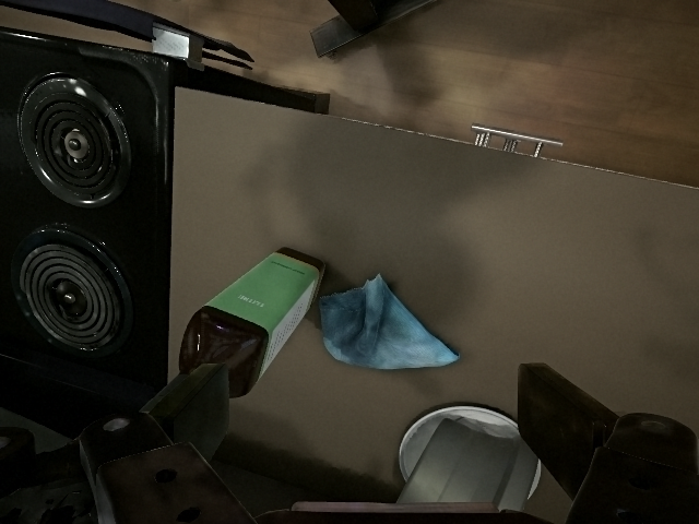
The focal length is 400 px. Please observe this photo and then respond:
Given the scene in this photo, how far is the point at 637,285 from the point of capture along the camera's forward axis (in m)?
0.490

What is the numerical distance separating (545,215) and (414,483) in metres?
0.360

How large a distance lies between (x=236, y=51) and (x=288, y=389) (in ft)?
2.267

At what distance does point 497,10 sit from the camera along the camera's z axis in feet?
3.914

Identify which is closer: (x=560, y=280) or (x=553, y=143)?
(x=560, y=280)

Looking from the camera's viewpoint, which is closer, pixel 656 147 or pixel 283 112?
pixel 283 112

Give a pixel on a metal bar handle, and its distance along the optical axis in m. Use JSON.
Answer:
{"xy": [540, 143], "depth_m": 0.566}

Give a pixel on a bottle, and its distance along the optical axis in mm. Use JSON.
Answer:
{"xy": [262, 305], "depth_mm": 403}

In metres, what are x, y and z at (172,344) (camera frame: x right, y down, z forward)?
(-0.298, 0.138, 0.669)

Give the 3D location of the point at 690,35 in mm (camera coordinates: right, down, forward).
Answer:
(959, -637, 1120)

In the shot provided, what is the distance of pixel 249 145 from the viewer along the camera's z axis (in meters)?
0.535

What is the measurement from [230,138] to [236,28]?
106.0 centimetres

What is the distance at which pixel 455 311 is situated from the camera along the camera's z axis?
54.9 cm

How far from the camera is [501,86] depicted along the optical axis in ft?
4.111

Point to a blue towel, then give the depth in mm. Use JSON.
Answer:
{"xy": [370, 321], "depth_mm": 549}

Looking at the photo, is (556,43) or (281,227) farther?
(556,43)

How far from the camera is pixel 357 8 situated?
1.018 metres

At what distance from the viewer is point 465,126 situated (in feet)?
4.295

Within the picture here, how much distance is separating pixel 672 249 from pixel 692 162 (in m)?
1.037

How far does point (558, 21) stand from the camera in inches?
46.10
